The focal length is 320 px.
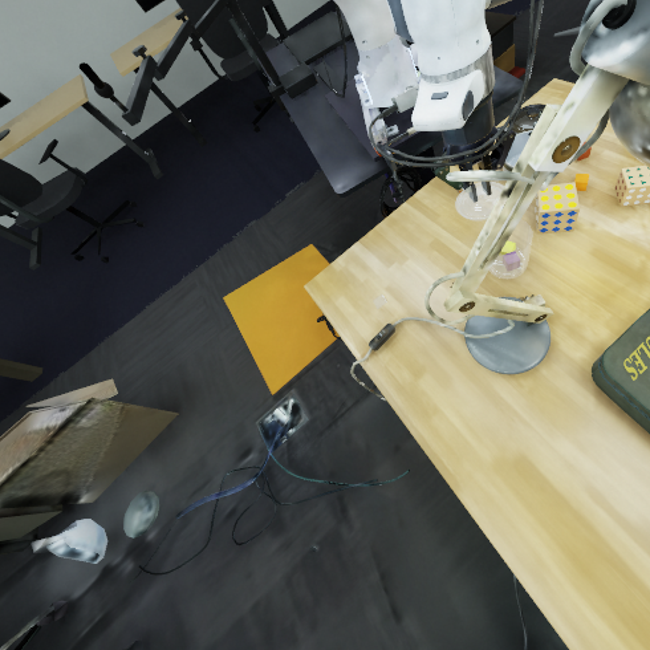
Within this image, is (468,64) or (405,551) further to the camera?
(405,551)

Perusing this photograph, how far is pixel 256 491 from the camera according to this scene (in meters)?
1.529

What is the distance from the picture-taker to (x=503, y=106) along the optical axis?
1.634 m

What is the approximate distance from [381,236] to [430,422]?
448 millimetres

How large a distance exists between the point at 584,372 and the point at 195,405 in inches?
69.80

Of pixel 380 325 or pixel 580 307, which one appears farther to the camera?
pixel 380 325

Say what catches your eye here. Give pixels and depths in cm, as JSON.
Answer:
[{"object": "large wooden cube", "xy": [561, 210], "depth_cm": 49.3}, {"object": "wooden puzzle cube", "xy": [630, 186], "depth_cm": 45.4}]

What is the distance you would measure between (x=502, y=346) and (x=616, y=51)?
47.9cm

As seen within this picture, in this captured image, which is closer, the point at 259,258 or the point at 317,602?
the point at 317,602

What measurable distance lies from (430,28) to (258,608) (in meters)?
1.695

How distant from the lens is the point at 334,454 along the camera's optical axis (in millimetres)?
1409

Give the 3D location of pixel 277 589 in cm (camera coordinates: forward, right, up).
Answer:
(134.4, -11.3, -90.3)

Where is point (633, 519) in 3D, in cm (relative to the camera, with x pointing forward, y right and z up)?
(38.3, 41.7, -25.7)

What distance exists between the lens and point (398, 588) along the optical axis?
3.735 ft

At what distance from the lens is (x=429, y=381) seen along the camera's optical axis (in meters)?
0.586

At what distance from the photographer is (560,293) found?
20.11 inches

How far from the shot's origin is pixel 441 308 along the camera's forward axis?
622 mm

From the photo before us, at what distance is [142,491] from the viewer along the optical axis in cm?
182.8
